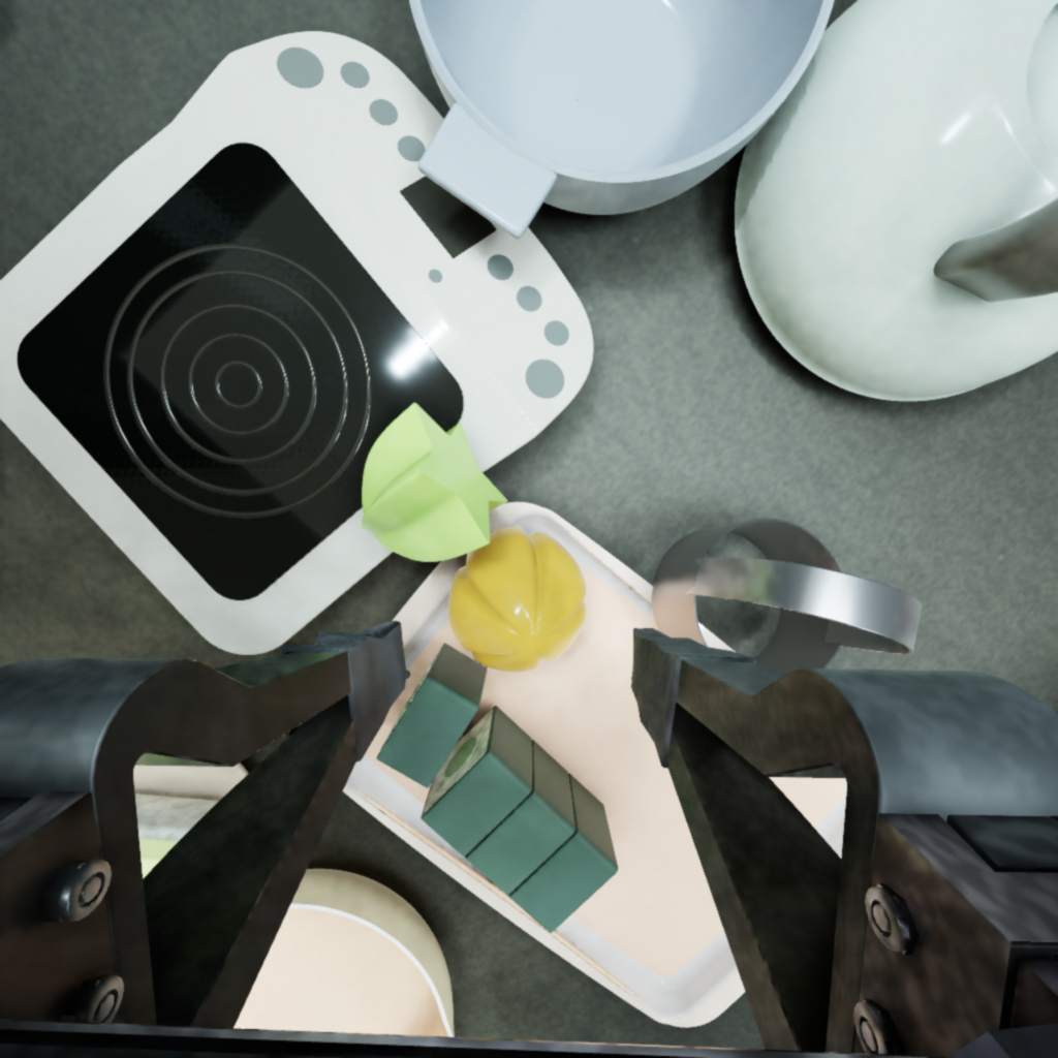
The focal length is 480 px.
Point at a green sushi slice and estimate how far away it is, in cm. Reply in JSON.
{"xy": [479, 783], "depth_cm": 16.9}
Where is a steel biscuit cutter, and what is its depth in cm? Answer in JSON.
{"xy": [822, 609], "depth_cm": 12.1}
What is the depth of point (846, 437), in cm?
19.4
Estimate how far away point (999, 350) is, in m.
0.148
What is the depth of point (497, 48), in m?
0.174
